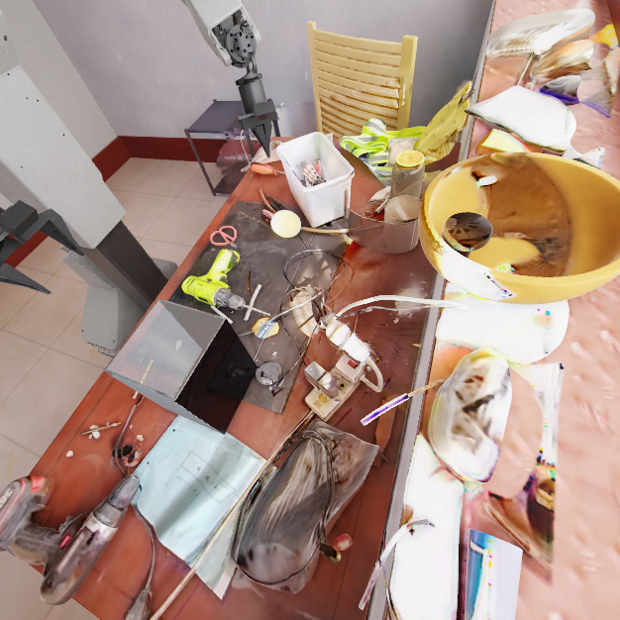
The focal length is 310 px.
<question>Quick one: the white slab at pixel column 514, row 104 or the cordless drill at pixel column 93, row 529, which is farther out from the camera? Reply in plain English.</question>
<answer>Looking at the cordless drill at pixel column 93, row 529 and the white slab at pixel column 514, row 104, the one further back is the white slab.</answer>
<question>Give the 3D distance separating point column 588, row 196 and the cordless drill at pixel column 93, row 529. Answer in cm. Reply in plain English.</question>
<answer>From point column 588, row 196 to the cordless drill at pixel column 93, row 529 it is 91.0 centimetres.</answer>
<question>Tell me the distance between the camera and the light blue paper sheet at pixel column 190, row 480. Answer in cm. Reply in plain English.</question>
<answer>The depth at the light blue paper sheet at pixel column 190, row 480 is 55.3 centimetres.</answer>
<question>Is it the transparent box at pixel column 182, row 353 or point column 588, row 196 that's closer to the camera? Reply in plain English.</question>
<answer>Measured from the camera, the closer of the transparent box at pixel column 182, row 353 and point column 588, row 196 is point column 588, row 196.</answer>
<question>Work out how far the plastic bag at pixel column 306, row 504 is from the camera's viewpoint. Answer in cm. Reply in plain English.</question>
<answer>From the viewpoint of this photo, the plastic bag at pixel column 306, row 504 is 47.7 centimetres away.</answer>
